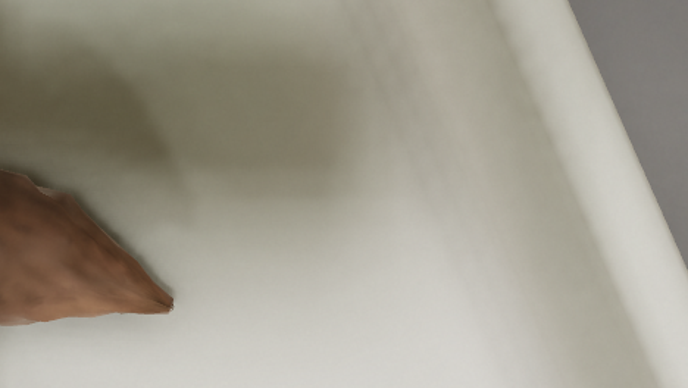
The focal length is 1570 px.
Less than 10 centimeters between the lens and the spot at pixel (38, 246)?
no
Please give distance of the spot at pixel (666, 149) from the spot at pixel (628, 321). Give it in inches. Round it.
Around 3 inches, point to point.
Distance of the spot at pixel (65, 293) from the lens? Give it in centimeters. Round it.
The camera is 26 centimeters from the spot at pixel (65, 293).
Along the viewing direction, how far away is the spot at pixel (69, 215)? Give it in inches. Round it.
It's about 10 inches away.
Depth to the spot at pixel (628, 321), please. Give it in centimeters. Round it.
20 centimeters, roughly.
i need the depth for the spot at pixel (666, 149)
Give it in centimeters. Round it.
I'd estimate 28 centimeters.
